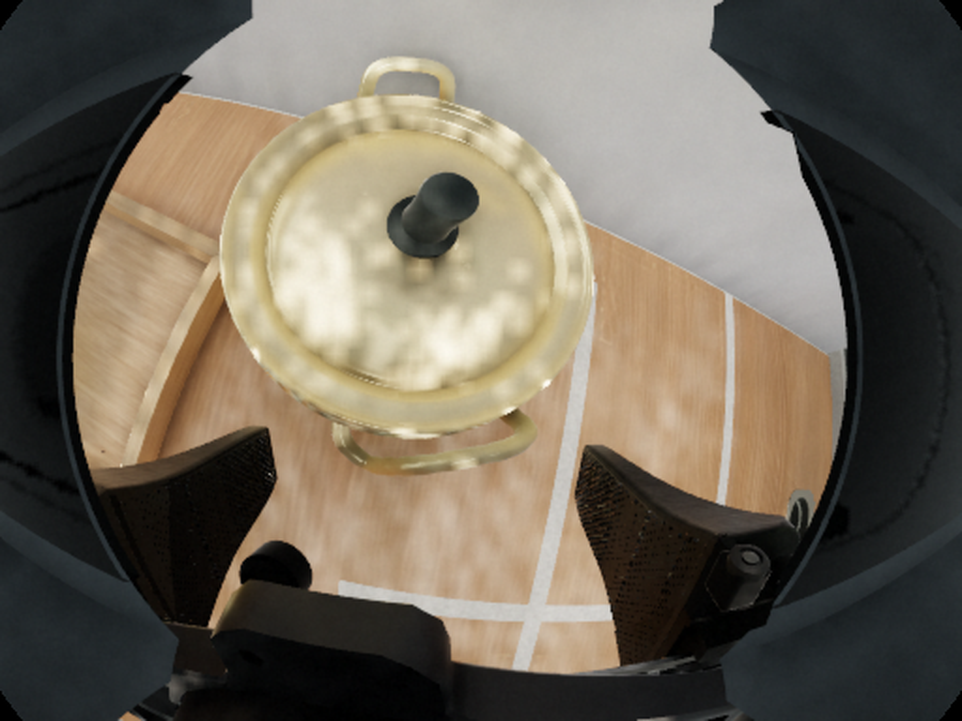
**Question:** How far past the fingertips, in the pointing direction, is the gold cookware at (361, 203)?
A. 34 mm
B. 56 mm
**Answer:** B

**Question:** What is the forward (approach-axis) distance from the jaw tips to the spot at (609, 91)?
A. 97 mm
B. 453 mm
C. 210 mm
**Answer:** A

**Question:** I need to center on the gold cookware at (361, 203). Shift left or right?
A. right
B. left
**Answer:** B

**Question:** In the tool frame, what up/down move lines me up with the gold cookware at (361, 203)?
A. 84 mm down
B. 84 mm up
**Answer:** B

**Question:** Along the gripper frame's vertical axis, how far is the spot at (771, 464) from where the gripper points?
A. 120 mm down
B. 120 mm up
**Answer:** A

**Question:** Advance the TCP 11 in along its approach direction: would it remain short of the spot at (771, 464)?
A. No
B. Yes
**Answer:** A

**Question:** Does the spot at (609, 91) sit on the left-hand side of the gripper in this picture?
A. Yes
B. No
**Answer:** B

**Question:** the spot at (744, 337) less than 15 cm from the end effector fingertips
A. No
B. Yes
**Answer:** A

